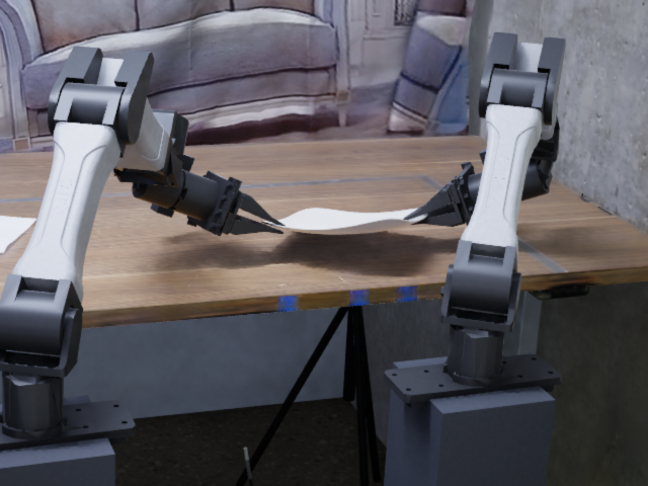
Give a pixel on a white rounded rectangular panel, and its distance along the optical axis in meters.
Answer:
(361, 221), 2.020 meters

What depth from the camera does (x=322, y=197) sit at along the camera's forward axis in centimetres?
220.4

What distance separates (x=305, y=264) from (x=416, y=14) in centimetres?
78.0

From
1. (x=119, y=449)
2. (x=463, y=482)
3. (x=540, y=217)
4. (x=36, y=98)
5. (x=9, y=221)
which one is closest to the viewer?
(x=463, y=482)

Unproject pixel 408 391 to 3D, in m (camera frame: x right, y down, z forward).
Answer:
(0.094, 0.165, 1.513)

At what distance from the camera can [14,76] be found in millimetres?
2318

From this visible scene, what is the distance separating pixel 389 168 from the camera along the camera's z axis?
7.839 feet

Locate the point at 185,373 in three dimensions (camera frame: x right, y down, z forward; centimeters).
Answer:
(-33.9, 31.9, 334.7)

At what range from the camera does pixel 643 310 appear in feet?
7.031

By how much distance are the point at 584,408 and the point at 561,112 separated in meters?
0.512

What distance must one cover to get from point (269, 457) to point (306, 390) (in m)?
0.322

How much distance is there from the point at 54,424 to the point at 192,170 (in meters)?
0.990

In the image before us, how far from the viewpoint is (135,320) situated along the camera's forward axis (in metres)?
1.730

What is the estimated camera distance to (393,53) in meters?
2.533

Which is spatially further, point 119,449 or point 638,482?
point 119,449

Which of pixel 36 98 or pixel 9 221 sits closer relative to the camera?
pixel 9 221

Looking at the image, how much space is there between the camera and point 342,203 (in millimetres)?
2184

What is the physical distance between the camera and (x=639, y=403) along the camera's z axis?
217.0 cm
